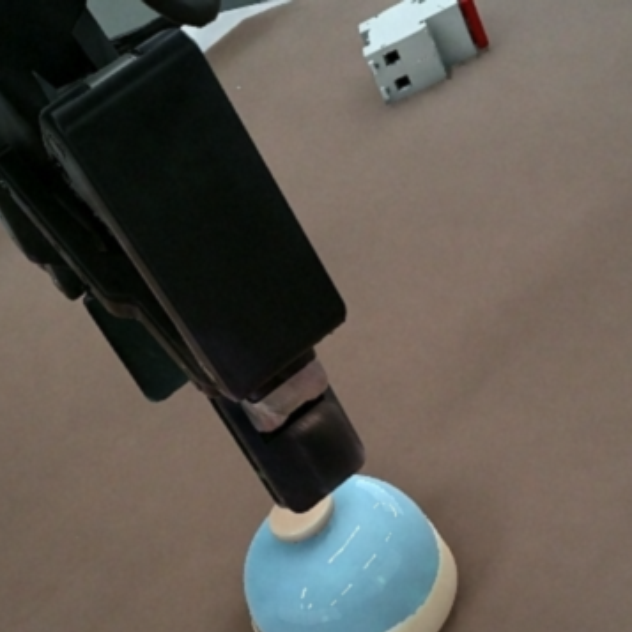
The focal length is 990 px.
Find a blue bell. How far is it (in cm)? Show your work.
Location: (376, 590)
Edges: (251, 621), (447, 545)
Size in pixels = sqrt((447 - 251)^2 + (621 - 545)^2) = 210 px
Physical size: about 6.2 cm
Depth = focal length * physical size / size in pixels = 990 * 6.2 / 210 = 29.2 cm
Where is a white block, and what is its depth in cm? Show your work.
Location: (423, 41)
Edges: (368, 65), (477, 15)
Size in pixels = sqrt((477 - 368)^2 + (65 - 15)^2) = 120 px
Physical size: about 7.7 cm
Depth = focal length * physical size / size in pixels = 990 * 7.7 / 120 = 63.5 cm
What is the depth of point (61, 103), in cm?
15.4
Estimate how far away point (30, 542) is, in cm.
42.6
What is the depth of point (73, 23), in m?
0.18
